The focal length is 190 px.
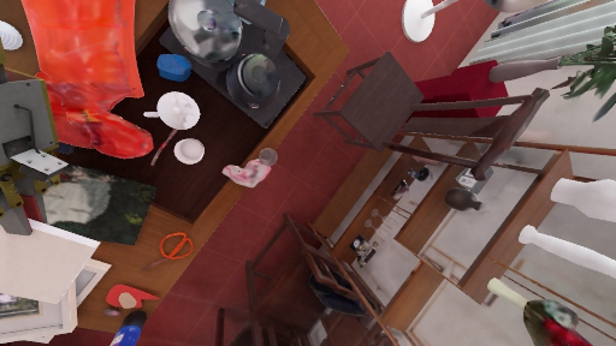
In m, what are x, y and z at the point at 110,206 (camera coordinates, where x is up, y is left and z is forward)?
(-0.092, 0.550, 0.530)

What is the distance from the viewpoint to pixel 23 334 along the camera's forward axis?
0.496 metres

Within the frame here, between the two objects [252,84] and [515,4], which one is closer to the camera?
[252,84]

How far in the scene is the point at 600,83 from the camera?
28.05 inches

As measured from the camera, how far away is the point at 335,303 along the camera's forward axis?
3.514ft

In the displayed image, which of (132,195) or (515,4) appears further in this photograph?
(515,4)

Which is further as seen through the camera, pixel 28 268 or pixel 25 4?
pixel 25 4

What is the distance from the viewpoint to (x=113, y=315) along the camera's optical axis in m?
0.604

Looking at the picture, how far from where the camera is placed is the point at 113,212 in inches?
21.11

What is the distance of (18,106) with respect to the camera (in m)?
0.210

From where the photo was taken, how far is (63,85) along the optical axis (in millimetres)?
420

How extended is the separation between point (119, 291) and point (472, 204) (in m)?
1.459

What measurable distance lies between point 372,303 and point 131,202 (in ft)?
3.801

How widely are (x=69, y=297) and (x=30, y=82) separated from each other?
0.617 metres

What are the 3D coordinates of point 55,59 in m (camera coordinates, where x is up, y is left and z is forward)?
(0.239, 0.530, 0.401)

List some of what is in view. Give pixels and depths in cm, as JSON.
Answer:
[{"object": "red plastic bag", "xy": [125, 138], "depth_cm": 48.2}, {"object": "dark vase", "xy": [461, 202], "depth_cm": 96.2}]

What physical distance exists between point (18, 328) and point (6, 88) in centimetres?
72.8

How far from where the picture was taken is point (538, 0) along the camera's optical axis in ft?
3.092
